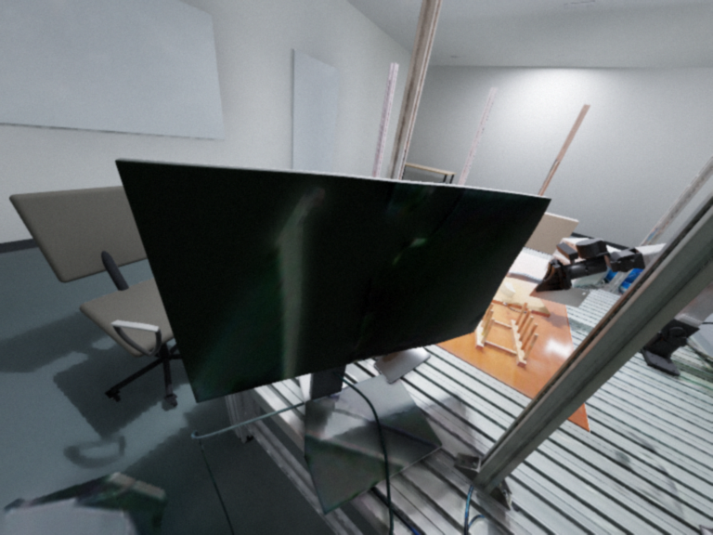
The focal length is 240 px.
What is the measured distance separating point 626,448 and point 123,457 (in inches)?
64.66

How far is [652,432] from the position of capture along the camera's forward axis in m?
0.572

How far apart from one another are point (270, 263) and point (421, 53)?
54.4 cm

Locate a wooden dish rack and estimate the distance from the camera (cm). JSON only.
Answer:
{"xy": [515, 333], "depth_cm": 78.1}

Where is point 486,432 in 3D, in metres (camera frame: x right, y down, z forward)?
(0.282, 0.359, 0.514)

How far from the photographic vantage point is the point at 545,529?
0.400 m

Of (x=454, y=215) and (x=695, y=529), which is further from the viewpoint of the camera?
(x=695, y=529)

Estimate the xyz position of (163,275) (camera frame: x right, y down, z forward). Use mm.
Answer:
(-186, 8, 228)

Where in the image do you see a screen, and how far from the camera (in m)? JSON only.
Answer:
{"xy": [239, 259], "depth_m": 0.250}

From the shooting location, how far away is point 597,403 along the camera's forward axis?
0.621 metres

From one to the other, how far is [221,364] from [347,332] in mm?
179

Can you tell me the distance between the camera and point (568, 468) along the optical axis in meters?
0.478

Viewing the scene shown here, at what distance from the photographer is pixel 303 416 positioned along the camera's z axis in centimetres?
49.8

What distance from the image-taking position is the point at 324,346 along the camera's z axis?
0.375 metres

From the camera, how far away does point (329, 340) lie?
37.1 cm

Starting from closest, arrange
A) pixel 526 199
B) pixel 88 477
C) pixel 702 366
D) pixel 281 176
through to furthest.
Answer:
1. pixel 281 176
2. pixel 526 199
3. pixel 702 366
4. pixel 88 477

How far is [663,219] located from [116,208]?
7.996ft

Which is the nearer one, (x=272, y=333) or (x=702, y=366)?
(x=272, y=333)

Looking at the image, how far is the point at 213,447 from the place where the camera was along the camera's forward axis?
102.5 centimetres
